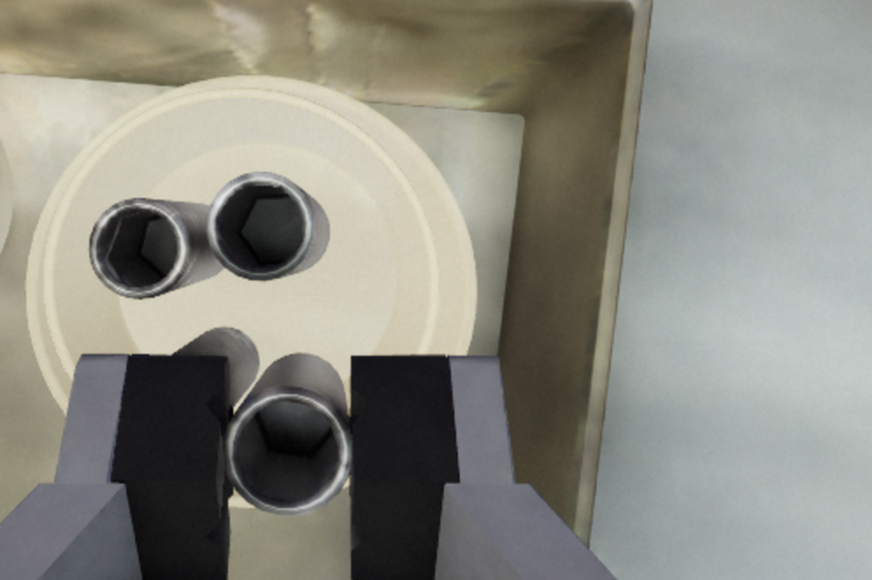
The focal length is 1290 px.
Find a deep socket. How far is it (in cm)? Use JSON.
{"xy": [276, 225], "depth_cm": 23.0}
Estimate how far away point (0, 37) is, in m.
0.248
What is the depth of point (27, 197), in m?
0.263
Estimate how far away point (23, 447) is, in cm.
26.3
